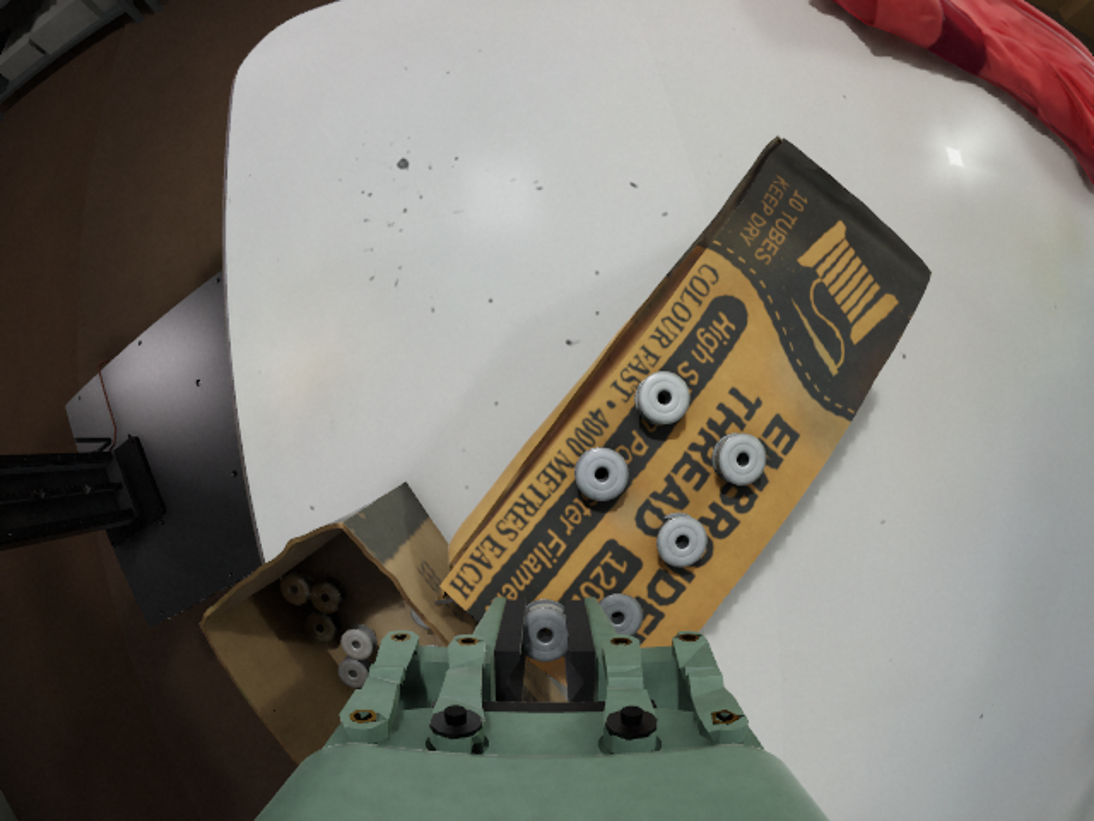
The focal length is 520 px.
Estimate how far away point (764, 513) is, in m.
0.219
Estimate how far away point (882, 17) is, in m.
0.304
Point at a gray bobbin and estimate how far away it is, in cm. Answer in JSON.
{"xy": [670, 392], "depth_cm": 21.1}
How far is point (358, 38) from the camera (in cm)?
33.2
